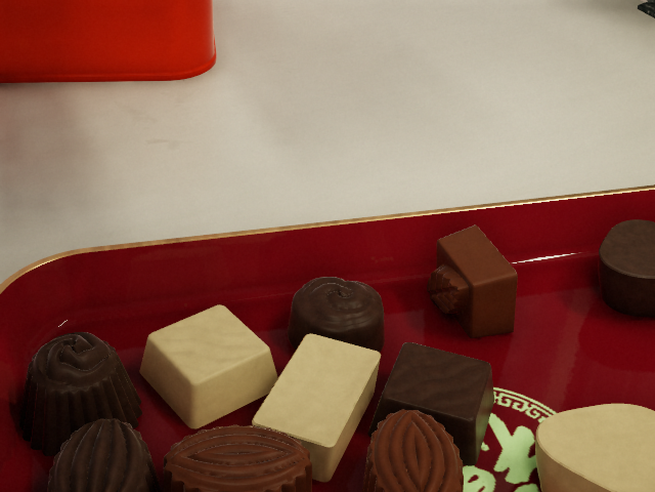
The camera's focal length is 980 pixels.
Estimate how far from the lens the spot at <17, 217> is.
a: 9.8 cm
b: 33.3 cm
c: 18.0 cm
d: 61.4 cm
b
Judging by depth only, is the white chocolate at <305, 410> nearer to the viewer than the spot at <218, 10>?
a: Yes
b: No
a
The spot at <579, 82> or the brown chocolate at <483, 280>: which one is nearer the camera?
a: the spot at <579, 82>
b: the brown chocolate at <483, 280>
b
